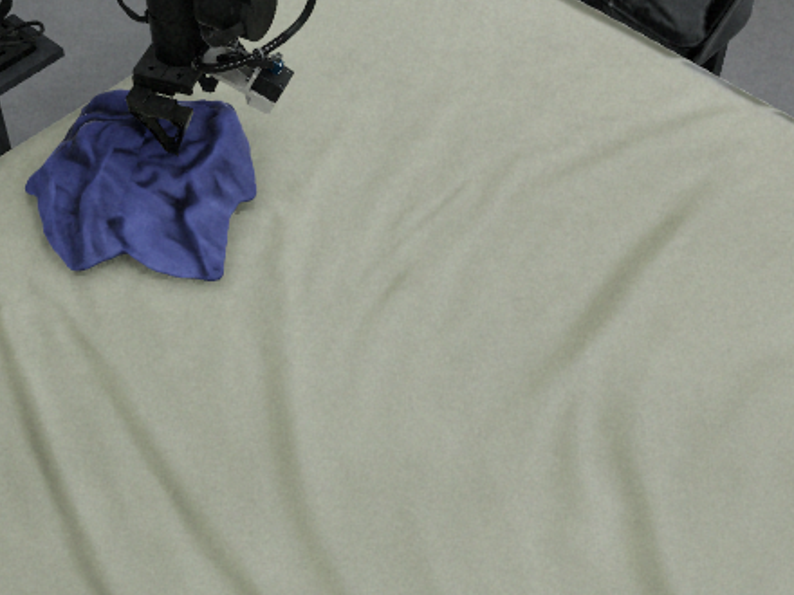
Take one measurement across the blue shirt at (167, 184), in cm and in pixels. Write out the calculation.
Actual span ~ 23.8 cm
Edges: (32, 174), (255, 192)
Span in the image = sqrt((255 - 32)**2 + (192 - 174)**2) = 224 px
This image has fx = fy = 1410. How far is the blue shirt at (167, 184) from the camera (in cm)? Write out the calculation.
Distance from the camera = focal length * actual span / span in the image = 1410 * 23.8 / 224 = 149.8 cm
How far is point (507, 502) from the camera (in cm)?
128.2
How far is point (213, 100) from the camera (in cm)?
164.0
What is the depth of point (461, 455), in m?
1.315
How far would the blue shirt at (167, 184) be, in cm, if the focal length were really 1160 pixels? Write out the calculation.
Distance from the camera = focal length * actual span / span in the image = 1160 * 23.8 / 224 = 123.2 cm
